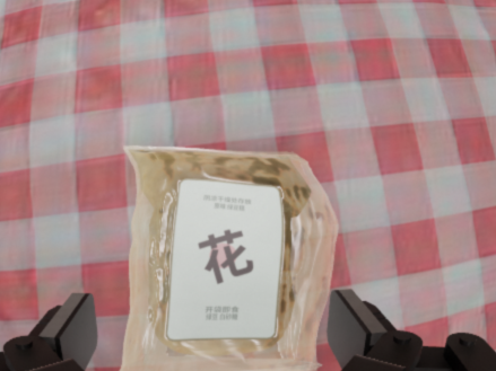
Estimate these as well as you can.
Question: How does the arm need to move the fingertips, in the gripper frame, to reach the snack packet at column 264, row 228, in cm?
Answer: Right: 2.2 centimeters, up: 2.5 centimeters, forward: 3.0 centimeters

Question: How does the arm need to move the fingertips, in the gripper frame, to reach pixel column 273, row 330, in cm?
Answer: Right: 2.6 centimeters, down: 1.7 centimeters, forward: 1.5 centimeters

Question: How does the arm need to move the fingertips, in the gripper frame, to reach pixel column 194, row 283, in cm?
Answer: Left: 0.7 centimeters, up: 0.2 centimeters, forward: 2.3 centimeters

